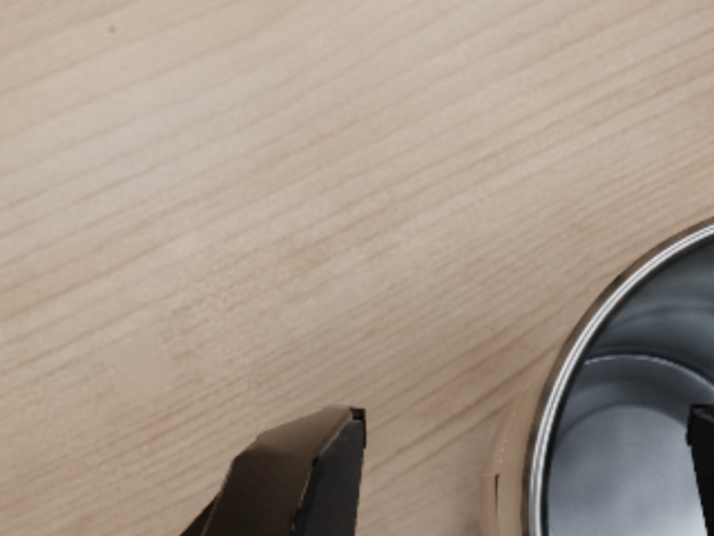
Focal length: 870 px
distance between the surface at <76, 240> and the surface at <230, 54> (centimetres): 5.3
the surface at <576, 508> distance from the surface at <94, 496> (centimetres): 9.9
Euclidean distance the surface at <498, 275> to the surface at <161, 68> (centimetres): 8.8
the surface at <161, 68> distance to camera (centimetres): 19.9
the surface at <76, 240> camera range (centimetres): 19.0
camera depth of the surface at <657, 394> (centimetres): 18.1
